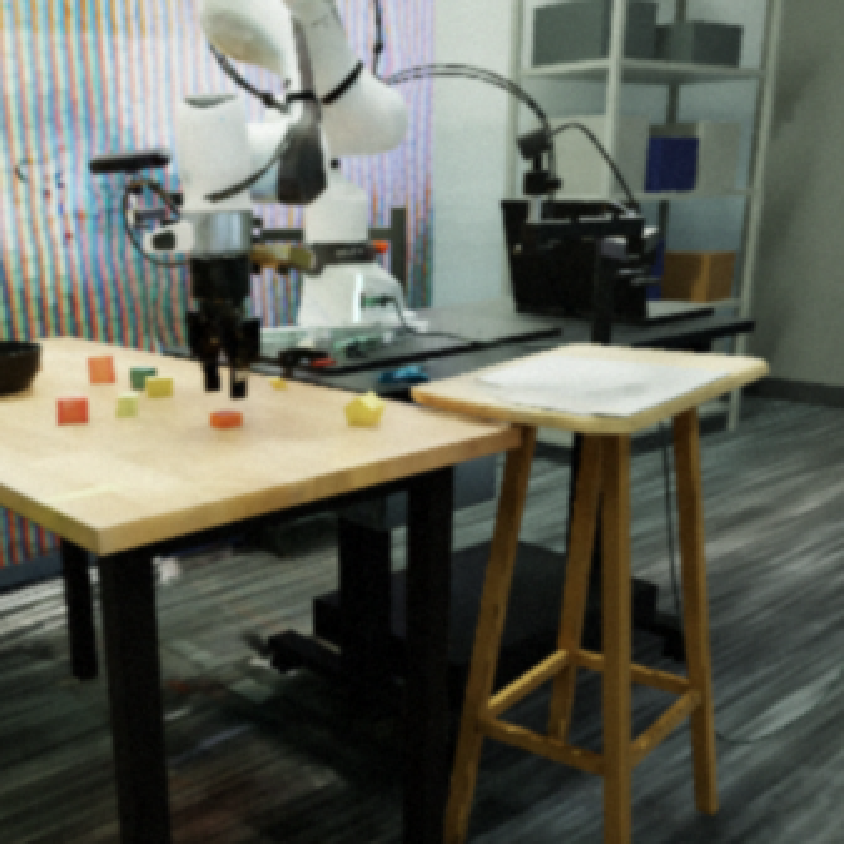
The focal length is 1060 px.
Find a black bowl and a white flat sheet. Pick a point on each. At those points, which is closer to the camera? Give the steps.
Black bowl: pixel (13, 366), depth ≈ 156.0 cm
White flat sheet: pixel (644, 386), depth ≈ 137.4 cm
Compare the depths: 137.4 < 156.0
Closer to the camera: white flat sheet
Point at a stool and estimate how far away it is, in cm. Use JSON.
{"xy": [614, 479], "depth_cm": 141.5}
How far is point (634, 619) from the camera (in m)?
2.290
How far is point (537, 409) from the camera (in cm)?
128.0
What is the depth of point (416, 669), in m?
1.432
